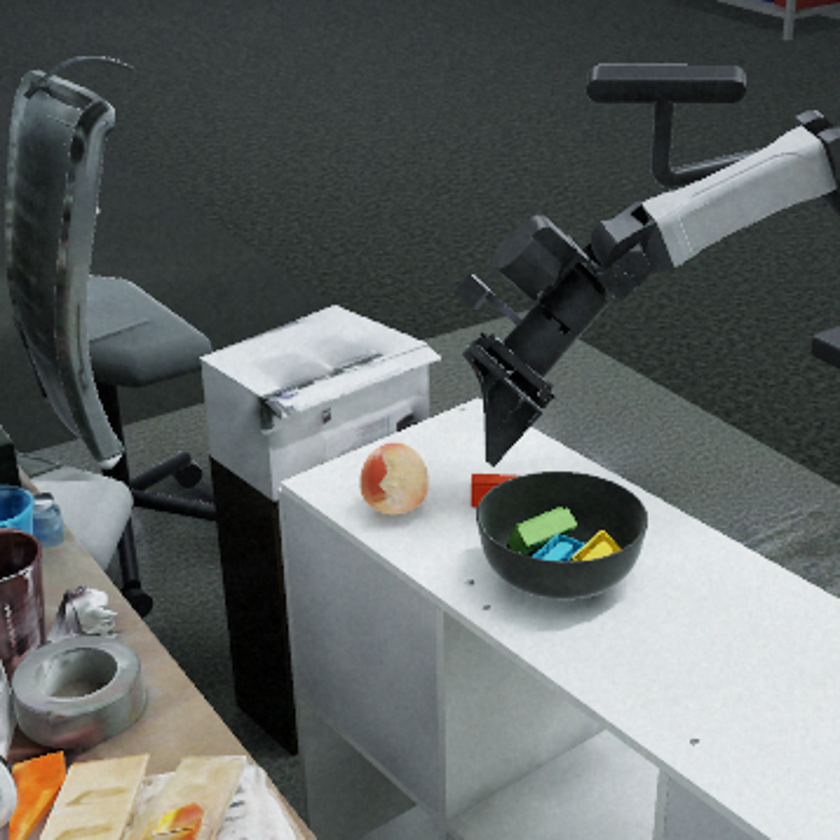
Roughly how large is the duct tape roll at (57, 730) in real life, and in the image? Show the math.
Real span: about 11.6 cm
Edges: (14, 704), (143, 679)
Apparent span = sqrt((143 - 14)^2 + (704 - 679)^2) = 131 px
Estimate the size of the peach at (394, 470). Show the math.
Real span: about 7.6 cm
Edges: (394, 441), (394, 513)
Apparent span = 513 - 441 = 72 px
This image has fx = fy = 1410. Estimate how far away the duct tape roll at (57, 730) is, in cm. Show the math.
Depth = focal length * real span / apparent span = 1410 * 11.6 / 131 = 124.9 cm
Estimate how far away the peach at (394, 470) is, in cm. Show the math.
Depth = focal length * real span / apparent span = 1410 * 7.6 / 72 = 148.8 cm
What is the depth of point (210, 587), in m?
2.609
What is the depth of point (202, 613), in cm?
254.0
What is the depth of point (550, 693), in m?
1.535
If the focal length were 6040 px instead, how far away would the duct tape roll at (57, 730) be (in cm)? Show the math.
Depth = focal length * real span / apparent span = 6040 * 11.6 / 131 = 534.8 cm
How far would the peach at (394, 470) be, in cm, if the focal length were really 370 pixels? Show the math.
Depth = focal length * real span / apparent span = 370 * 7.6 / 72 = 39.1 cm
